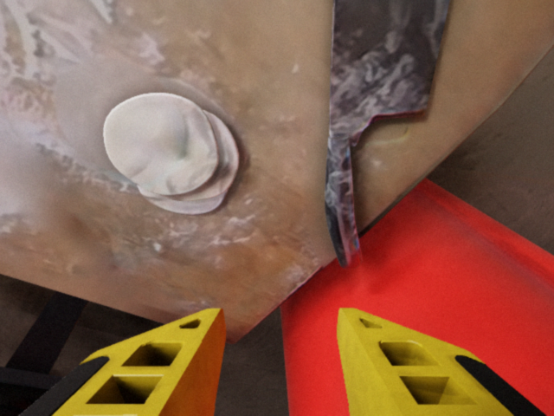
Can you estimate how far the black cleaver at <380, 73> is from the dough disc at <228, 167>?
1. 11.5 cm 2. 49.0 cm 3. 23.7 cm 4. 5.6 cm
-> 1.
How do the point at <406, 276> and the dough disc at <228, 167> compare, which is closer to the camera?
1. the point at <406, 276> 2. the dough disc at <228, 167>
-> 2.
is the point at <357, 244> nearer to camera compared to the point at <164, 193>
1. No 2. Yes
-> 1.
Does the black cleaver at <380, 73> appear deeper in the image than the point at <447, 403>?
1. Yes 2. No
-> 1.
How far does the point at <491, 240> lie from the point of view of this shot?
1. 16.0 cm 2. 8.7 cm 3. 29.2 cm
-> 3.
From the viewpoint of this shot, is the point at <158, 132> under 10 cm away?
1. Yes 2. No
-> 2.
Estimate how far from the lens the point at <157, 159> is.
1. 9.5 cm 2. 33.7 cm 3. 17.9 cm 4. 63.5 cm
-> 3.
